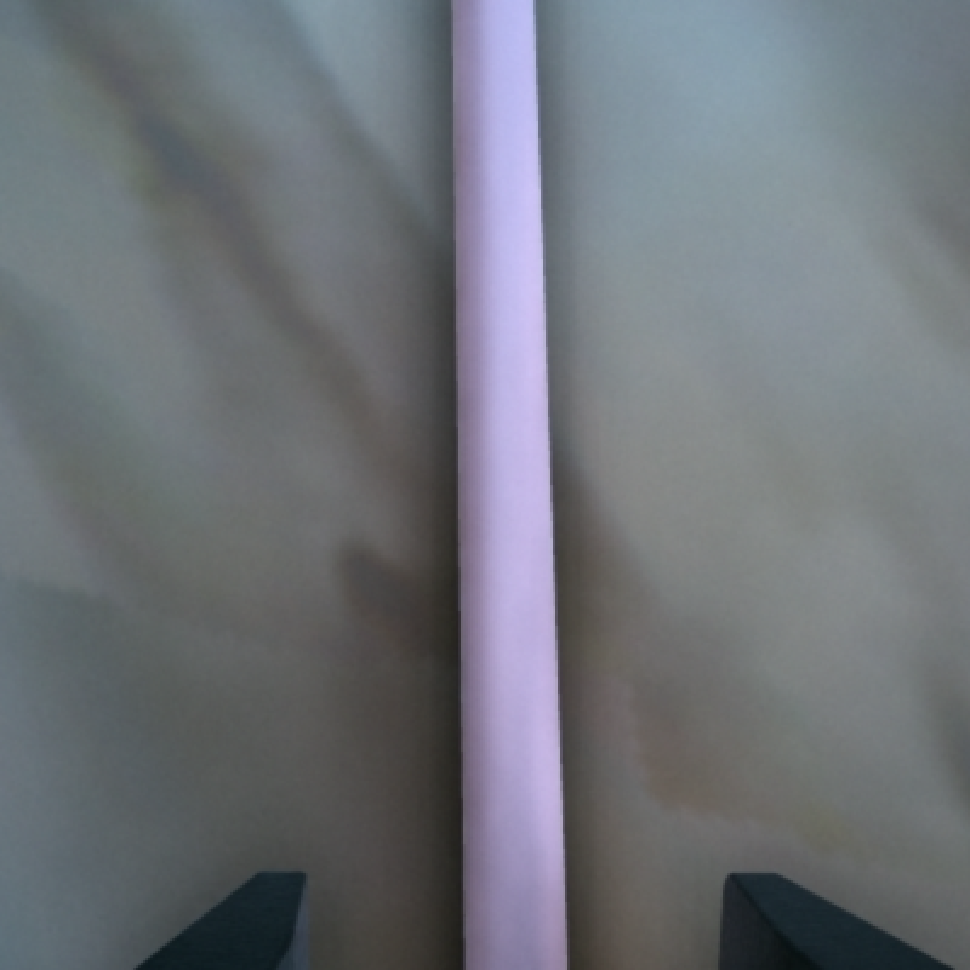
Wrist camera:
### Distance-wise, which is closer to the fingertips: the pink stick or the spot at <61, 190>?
the pink stick

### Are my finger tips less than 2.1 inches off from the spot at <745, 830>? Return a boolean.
true

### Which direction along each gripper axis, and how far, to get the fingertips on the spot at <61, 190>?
left: 1.7 inches, up: 2.1 inches, forward: 2.1 inches

